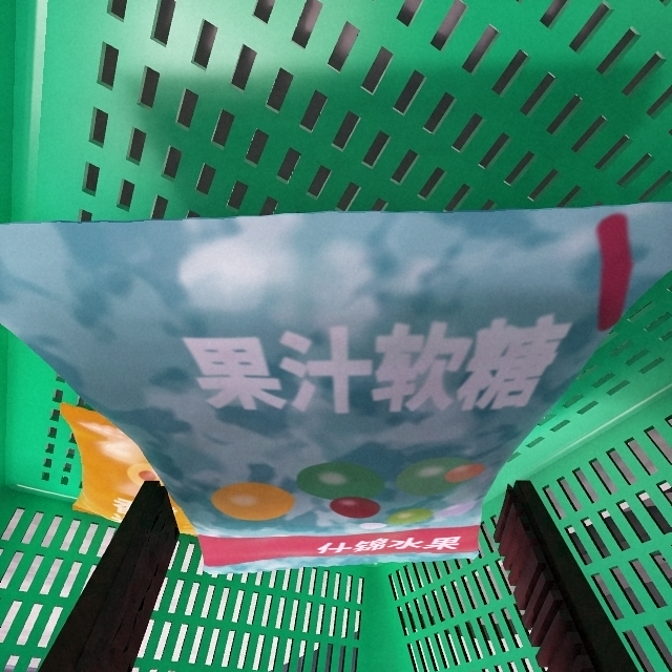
The green plastic bin at column 33, row 83 is on the left or the right of the end effector?
left
What distance along the pointing axis separates the jaws from the green plastic bin at column 33, row 83 in millimetres? Leave out the unit.
12
How far is the green plastic bin at column 33, row 83 from the tool's pointing line, up or down, in the wrist camera image in millimetres?
up: 103
